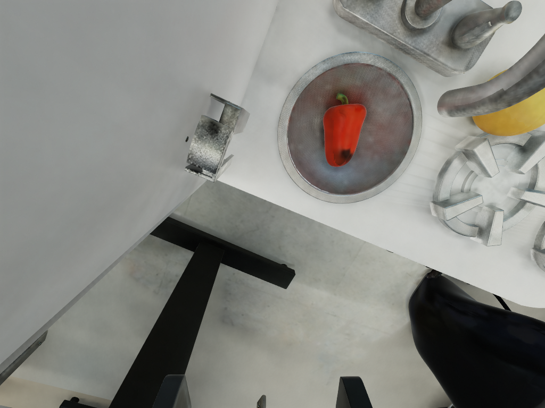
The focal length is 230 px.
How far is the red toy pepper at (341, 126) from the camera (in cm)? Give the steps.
True span ≈ 7.5 cm
Edges: (330, 165), (348, 104)
Apparent span = √((348 − 330)² + (165 − 104)²) = 64 px
Depth = focal length × true span ÷ apparent span = 230 × 7.5 ÷ 64 = 27.0 cm
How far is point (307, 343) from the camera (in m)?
0.954
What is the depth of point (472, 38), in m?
0.202
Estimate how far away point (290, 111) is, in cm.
24.9
